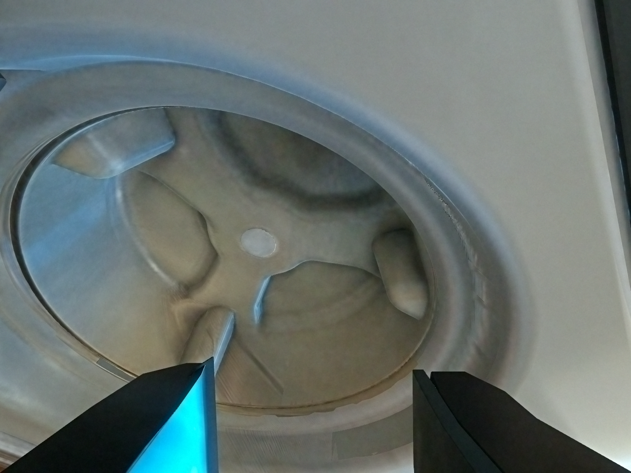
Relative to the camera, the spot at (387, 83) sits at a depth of 2.9 inches.
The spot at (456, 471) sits 1.7 inches from the camera.
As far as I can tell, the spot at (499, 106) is 2.9 inches from the camera.
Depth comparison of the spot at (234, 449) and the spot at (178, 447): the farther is the spot at (234, 449).
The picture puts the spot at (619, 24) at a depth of 3.0 inches.
